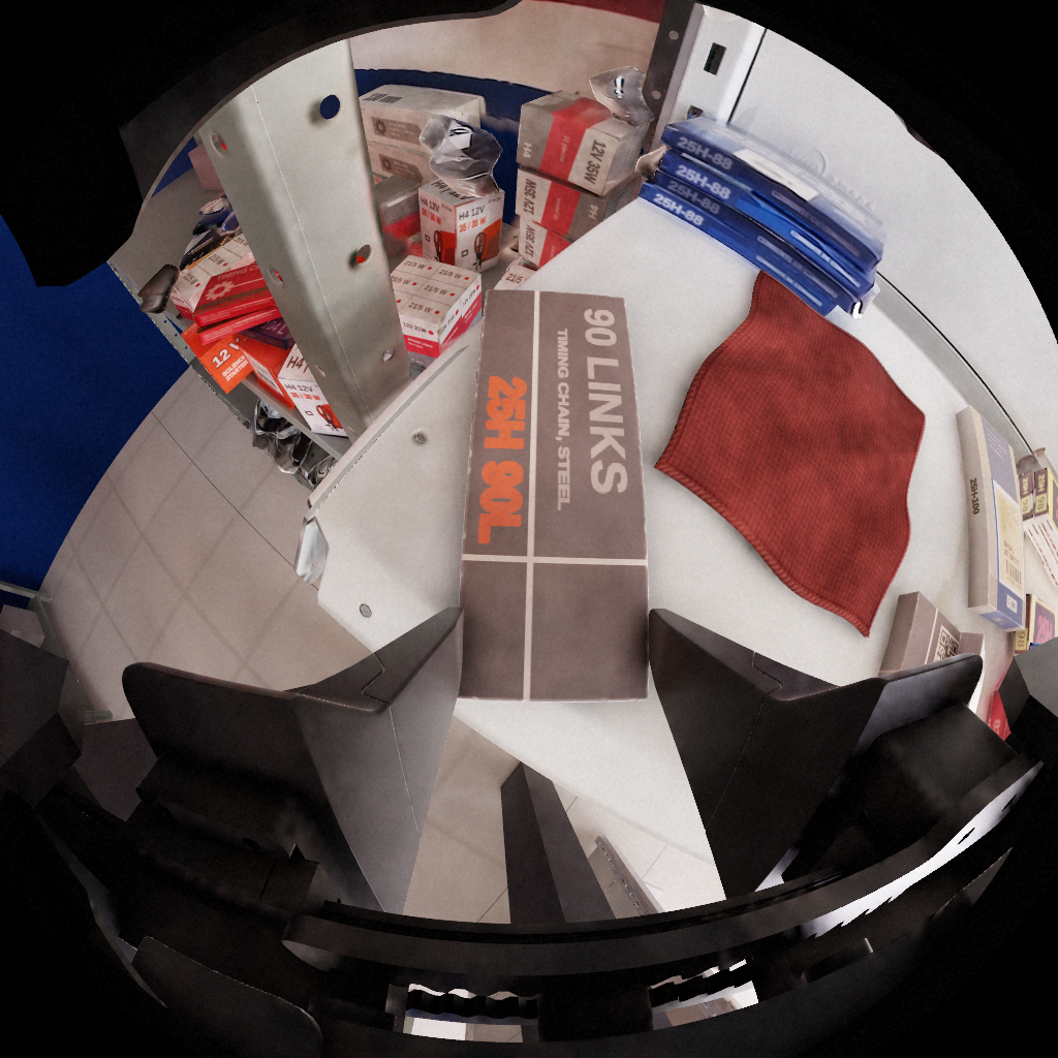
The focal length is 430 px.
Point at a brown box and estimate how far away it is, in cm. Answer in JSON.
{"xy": [558, 505], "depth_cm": 11.5}
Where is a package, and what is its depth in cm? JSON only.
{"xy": [465, 158], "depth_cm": 24.7}
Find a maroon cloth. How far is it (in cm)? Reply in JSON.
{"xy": [765, 425], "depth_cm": 15.2}
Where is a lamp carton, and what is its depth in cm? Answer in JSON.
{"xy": [574, 133], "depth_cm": 20.3}
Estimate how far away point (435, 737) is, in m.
0.079
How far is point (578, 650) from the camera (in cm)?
10.5
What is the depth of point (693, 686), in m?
0.081
